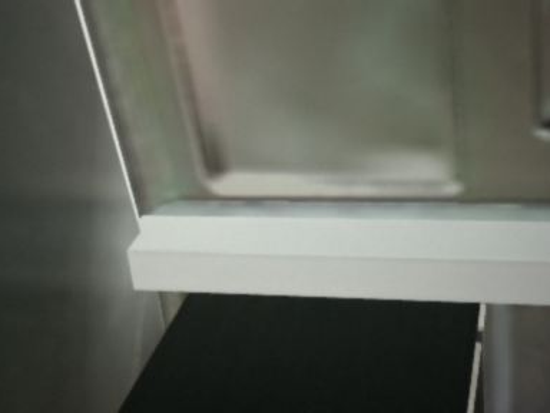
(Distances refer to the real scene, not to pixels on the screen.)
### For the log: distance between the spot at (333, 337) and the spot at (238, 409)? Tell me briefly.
Somewhere around 5.4 cm.

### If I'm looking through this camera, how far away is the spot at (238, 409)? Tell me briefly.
I'd estimate 36.2 cm.

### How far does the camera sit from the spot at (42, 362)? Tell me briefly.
Approximately 33.5 cm.

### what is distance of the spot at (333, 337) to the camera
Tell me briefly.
Roughly 39.7 cm from the viewpoint.

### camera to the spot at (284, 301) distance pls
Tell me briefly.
Roughly 42.4 cm.

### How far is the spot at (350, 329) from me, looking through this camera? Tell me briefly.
About 40.1 cm.

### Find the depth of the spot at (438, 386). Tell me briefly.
It's roughly 36.2 cm from the lens.

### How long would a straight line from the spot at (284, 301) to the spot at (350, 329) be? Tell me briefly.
Just about 3.6 cm.

